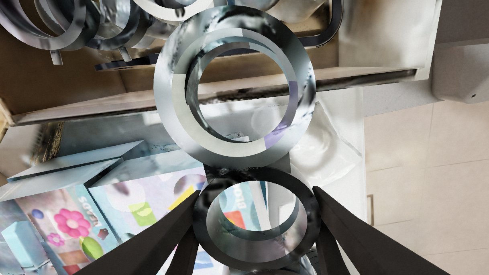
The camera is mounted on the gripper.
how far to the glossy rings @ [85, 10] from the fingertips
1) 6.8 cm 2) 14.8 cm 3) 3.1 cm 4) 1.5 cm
2)
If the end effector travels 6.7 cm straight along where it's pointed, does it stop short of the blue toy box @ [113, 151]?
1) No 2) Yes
2)
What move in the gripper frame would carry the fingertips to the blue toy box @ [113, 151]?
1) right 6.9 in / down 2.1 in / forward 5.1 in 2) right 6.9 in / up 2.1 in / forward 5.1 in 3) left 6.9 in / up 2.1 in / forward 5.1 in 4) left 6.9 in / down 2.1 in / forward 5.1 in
4)
